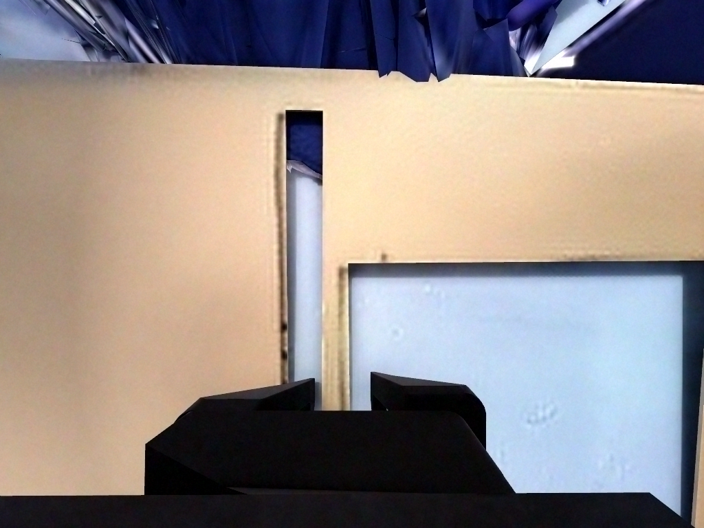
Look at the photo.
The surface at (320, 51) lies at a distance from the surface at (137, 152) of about one hundred five millimetres.
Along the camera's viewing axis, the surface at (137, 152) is one hundred twenty-five millimetres out.
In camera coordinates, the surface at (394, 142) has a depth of one hundred twenty-five millimetres.
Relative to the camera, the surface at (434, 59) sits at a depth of one hundred nineteen millimetres.
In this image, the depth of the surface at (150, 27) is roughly one hundred seventeen millimetres.
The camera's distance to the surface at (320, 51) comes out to one hundred nineteen millimetres.
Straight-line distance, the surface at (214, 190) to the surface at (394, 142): ninety-five millimetres.
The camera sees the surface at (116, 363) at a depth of one hundred thirty-two millimetres.
